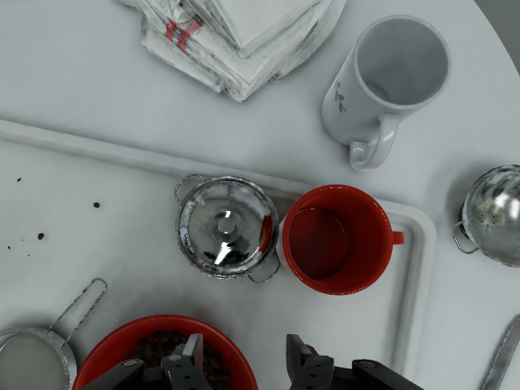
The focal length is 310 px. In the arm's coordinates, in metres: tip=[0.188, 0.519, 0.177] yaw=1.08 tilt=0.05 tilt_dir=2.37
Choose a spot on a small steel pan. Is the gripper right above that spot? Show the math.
Small steel pan: at (0, 377)
Going straight down, the gripper lands at: (239, 306)
Gap right in the picture ≈ -0.243 m
Gap up in the picture ≈ -0.069 m
Picture right, in the arm's axes = (cos(yaw), sin(yaw)) = (cos(1.08), sin(1.08)) = (0.471, 0.882)
Picture up, in the arm's axes = (-sin(yaw), cos(yaw)) = (-0.882, 0.471)
Move = gap right × picture right + gap up × picture up = -0.243 × (0.471, 0.882) + (-0.069) × (-0.882, 0.471) = (-0.054, -0.247) m
New position = tip + move = (0.188, 0.519) + (-0.054, -0.247) = (0.134, 0.272) m
Distance to move = √((-0.054)² + (-0.247)²) = 0.253 m
Lined up (within 0.02 m)? 0.253 ≥ 0.02, so no
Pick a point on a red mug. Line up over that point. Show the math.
Red mug: at (326, 250)
Going straight down, the gripper lands at: (239, 306)
Gap right in the picture ≈ 0.093 m
Gap up in the picture ≈ 0.059 m
Picture right, in the arm's axes = (cos(yaw), sin(yaw)) = (cos(1.08), sin(1.08)) = (0.471, 0.882)
Picture up, in the arm's axes = (-sin(yaw), cos(yaw)) = (-0.882, 0.471)
Move = gap right × picture right + gap up × picture up = 0.093 × (0.471, 0.882) + 0.059 × (-0.882, 0.471) = (-0.008, 0.110) m
New position = tip + move = (0.188, 0.519) + (-0.008, 0.110) = (0.180, 0.629) m
Distance to move = √((-0.008)² + 0.110²) = 0.110 m
Lined up before the move (within 0.02 m)? 0.110 ≥ 0.02, so no
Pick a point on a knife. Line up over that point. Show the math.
Knife: at (496, 378)
Going straight down, the gripper lands at: (239, 306)
Gap right in the picture ≈ 0.268 m
Gap up in the picture ≈ -0.075 m
Picture right, in the arm's axes = (cos(yaw), sin(yaw)) = (cos(1.08), sin(1.08)) = (0.471, 0.882)
Picture up, in the arm's axes = (-sin(yaw), cos(yaw)) = (-0.882, 0.471)
Move = gap right × picture right + gap up × picture up = 0.268 × (0.471, 0.882) + (-0.075) × (-0.882, 0.471) = (0.192, 0.201) m
New position = tip + move = (0.188, 0.519) + (0.192, 0.201) = (0.380, 0.720) m
Distance to move = √(0.192² + 0.201²) = 0.278 m
Lined up before the move (within 0.02 m)? 0.278 ≥ 0.02, so no
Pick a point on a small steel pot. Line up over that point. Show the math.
Small steel pot: at (271, 203)
Going straight down, the gripper lands at: (239, 306)
Gap right in the picture ≈ 0.031 m
Gap up in the picture ≈ 0.104 m
Picture right, in the arm's axes = (cos(yaw), sin(yaw)) = (cos(1.08), sin(1.08)) = (0.471, 0.882)
Picture up, in the arm's axes = (-sin(yaw), cos(yaw)) = (-0.882, 0.471)
Move = gap right × picture right + gap up × picture up = 0.031 × (0.471, 0.882) + 0.104 × (-0.882, 0.471) = (-0.077, 0.076) m
New position = tip + move = (0.188, 0.519) + (-0.077, 0.076) = (0.111, 0.595) m
Distance to move = √((-0.077)² + 0.076²) = 0.108 m
Lined up before the move (within 0.02 m)? 0.108 ≥ 0.02, so no
